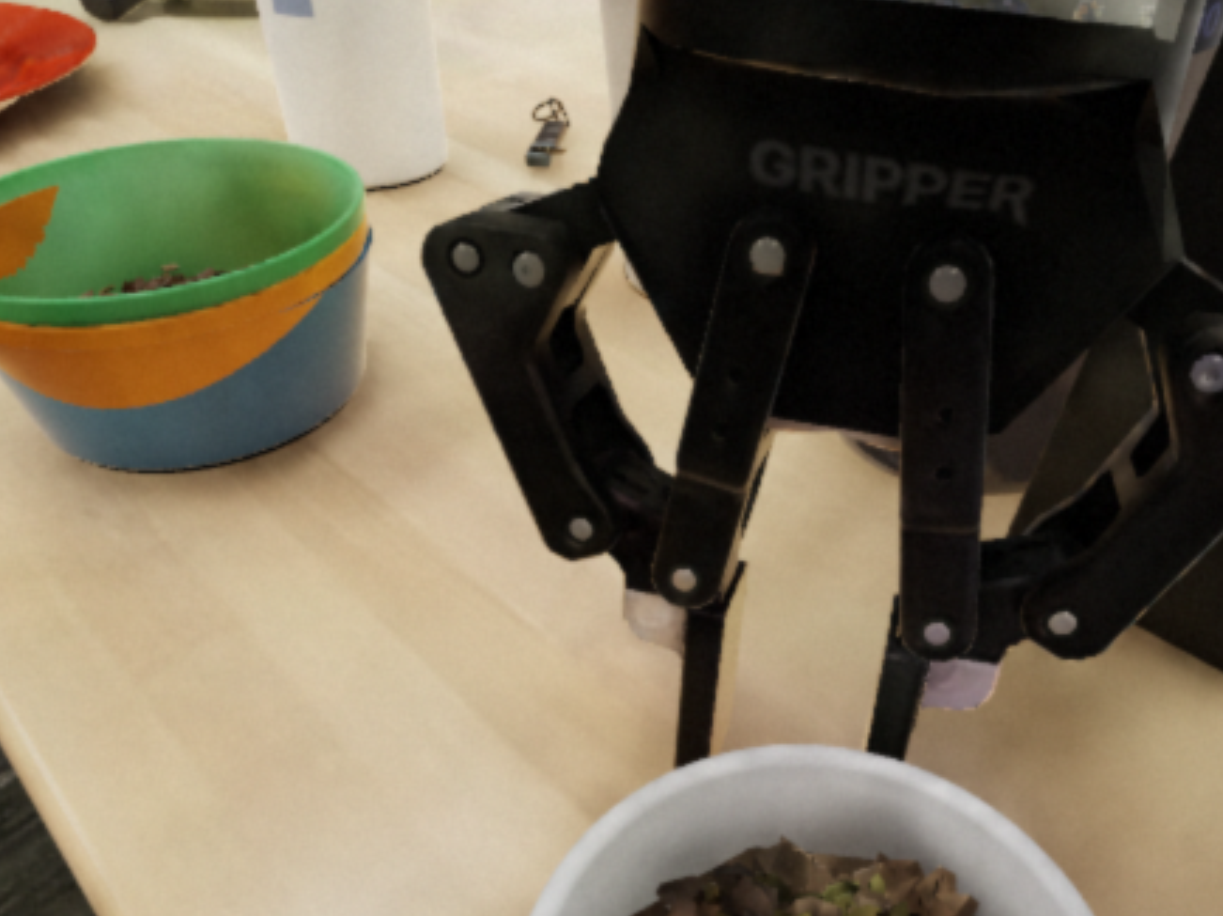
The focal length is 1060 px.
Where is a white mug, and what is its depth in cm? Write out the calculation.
Position in the image: (353, 83)
Endpoints: (273, 70), (436, 53)
Size in pixels = sqrt((436 - 273)^2 + (70 - 53)^2) = 164 px
True size ≈ 6.9 cm
Distance from the camera = focal length * true size / size in pixels = 1060 * 6.9 / 164 = 44.6 cm
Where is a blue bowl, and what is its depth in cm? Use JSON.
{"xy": [294, 395], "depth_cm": 31.6}
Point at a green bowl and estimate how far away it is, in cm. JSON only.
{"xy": [201, 201], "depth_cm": 36.5}
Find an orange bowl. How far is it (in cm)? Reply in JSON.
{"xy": [57, 373], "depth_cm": 28.1}
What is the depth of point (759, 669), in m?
0.258
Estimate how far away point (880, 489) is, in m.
0.317
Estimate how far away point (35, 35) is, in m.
0.615
